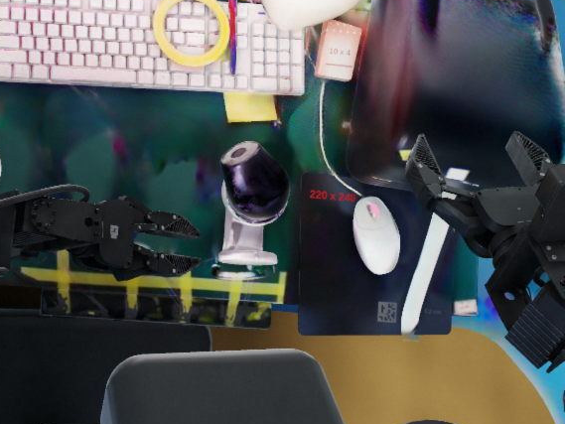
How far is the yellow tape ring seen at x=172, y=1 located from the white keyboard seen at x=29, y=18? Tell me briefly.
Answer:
Around 0.6 feet, point to point.
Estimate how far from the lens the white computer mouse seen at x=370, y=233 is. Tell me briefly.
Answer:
Maybe 4.3 feet.
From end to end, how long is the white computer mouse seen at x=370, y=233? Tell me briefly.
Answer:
About 0.4 feet.
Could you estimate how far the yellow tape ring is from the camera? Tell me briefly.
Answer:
Maybe 4.2 feet.
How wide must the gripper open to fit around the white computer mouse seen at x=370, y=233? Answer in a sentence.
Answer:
My estimate is 0.2 feet.
